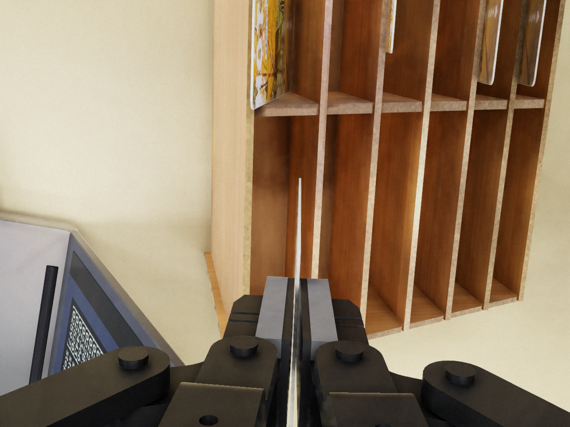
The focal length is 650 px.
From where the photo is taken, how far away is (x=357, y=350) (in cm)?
11.2

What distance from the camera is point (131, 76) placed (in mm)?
342

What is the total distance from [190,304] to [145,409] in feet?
0.919

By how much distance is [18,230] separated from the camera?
1.106 ft

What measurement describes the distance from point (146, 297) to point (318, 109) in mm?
189

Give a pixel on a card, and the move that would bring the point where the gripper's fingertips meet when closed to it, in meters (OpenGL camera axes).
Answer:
(273, 28), offset (-0.007, 0.092, -0.074)

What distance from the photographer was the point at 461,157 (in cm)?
28.0

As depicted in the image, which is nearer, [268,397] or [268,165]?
[268,397]

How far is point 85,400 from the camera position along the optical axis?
0.316 feet

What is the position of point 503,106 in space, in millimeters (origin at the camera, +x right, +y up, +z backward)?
(96, 47, -285)

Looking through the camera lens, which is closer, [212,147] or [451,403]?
[451,403]

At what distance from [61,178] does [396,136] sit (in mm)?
181

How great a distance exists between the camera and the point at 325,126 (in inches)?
9.27

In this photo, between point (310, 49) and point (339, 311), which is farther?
point (310, 49)

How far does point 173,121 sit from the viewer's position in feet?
1.156

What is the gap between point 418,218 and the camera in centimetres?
27.2

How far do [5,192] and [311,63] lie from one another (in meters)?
0.194

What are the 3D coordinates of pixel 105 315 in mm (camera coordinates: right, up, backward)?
(-80, -45, -287)
